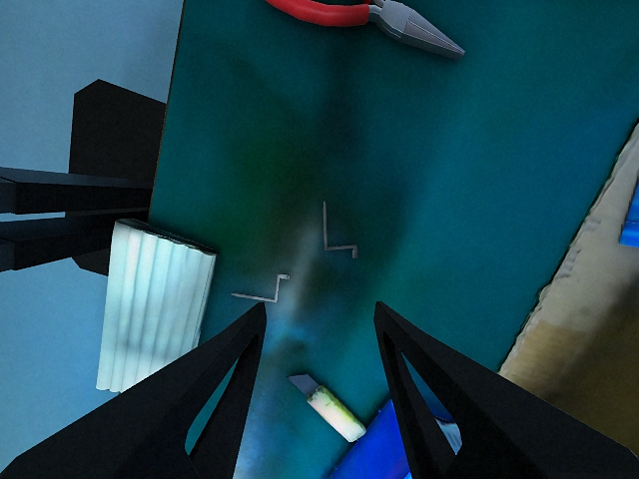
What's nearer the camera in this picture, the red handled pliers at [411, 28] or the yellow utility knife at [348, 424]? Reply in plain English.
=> The red handled pliers is in front.
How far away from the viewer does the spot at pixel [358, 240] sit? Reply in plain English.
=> Looks like 0.175 m.
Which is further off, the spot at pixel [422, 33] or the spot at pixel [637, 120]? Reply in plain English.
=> The spot at pixel [637, 120] sits farther back.
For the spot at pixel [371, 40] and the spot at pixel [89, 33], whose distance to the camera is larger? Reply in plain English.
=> the spot at pixel [89, 33]
